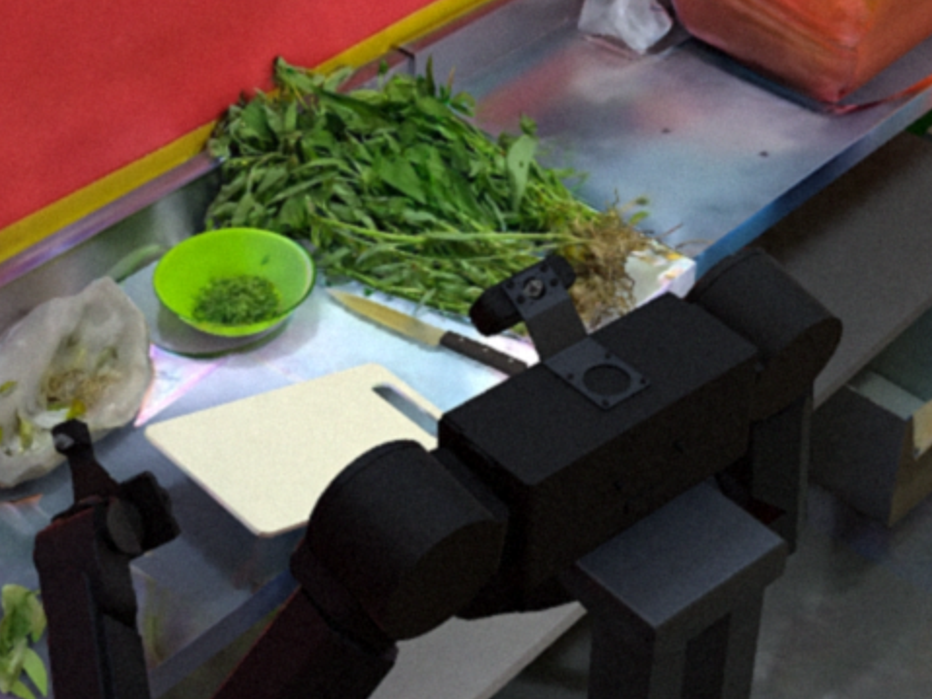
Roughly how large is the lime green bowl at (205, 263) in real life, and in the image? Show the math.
True size ≈ 18.1 cm
Opposite edges: (151, 282), (314, 282)
Apparent size = 314 − 151 = 163 px
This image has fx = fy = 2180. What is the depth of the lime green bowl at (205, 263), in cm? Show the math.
Distance = focal length × true size / apparent size = 2180 × 18.1 / 163 = 242.1 cm
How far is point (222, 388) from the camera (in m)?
2.406
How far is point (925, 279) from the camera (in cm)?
356.1
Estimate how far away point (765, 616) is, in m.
3.353
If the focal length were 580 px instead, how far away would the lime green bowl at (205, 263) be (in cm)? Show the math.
Distance = focal length × true size / apparent size = 580 × 18.1 / 163 = 64.4 cm
